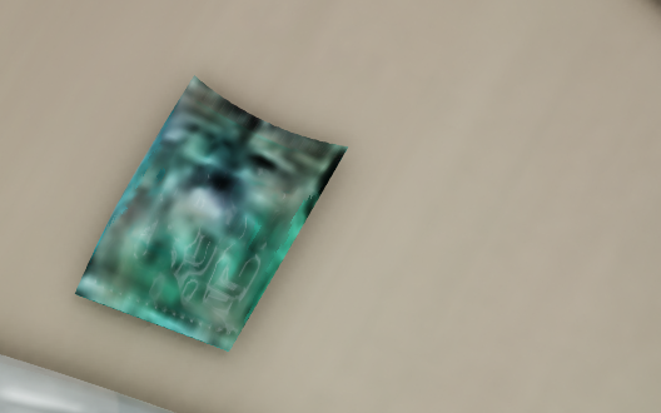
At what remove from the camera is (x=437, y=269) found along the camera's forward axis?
0.786m

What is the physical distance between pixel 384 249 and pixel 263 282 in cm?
2.9

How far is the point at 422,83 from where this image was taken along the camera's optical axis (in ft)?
2.629

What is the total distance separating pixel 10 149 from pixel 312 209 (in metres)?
0.065

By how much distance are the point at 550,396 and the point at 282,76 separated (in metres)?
0.091

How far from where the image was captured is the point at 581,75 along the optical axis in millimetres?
804

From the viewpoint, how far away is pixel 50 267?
0.782 meters

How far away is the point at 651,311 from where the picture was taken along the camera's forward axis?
2.575 feet

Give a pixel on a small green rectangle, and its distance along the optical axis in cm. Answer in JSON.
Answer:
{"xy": [170, 228], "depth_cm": 77.4}

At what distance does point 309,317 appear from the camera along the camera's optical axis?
78.0cm

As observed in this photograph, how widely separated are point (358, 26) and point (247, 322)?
0.072 metres

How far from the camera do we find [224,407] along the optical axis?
0.772 meters

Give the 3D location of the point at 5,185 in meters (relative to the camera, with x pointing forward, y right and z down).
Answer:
(0.788, -0.069, -0.004)

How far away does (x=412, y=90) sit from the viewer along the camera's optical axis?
80.1 cm

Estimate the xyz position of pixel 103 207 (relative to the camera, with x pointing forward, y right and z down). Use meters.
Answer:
(0.787, -0.048, 0.000)
